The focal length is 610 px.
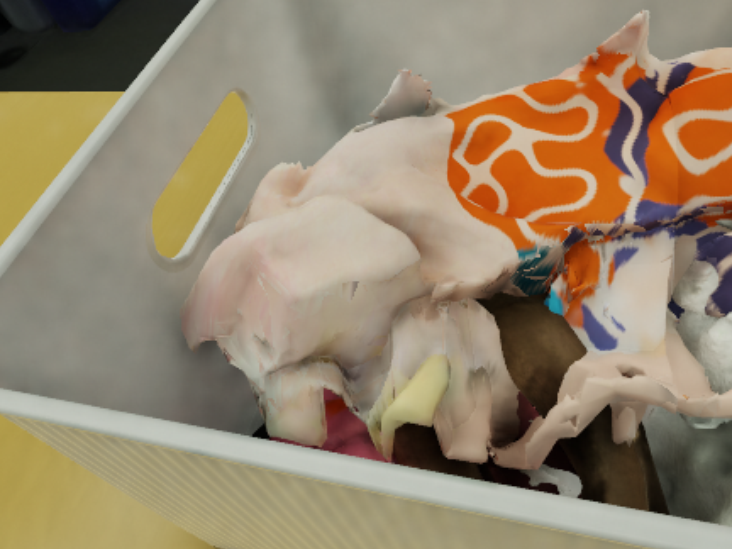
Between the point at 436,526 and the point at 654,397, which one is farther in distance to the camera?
the point at 654,397

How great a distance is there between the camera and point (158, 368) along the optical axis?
0.247 metres

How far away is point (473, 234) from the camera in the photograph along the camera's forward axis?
0.218m

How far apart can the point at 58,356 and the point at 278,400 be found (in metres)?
0.077

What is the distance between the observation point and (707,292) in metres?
0.219

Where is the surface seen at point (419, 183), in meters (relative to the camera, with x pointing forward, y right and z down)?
(0.225, 0.019, -0.033)

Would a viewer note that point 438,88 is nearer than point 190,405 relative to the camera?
No

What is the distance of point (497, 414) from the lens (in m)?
0.234

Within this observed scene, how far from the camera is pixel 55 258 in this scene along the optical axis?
197 mm

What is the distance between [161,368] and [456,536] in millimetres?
153

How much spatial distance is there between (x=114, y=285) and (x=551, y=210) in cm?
16.3

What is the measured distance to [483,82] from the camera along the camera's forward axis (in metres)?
0.361

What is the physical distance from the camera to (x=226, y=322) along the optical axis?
23.1 centimetres

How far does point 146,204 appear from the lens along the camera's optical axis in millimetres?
238

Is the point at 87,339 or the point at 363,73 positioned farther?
the point at 363,73

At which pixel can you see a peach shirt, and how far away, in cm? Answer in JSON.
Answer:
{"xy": [651, 136], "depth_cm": 21.9}

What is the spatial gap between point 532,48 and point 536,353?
0.643ft

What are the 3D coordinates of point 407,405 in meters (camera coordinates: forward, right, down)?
(0.195, 0.013, 0.042)
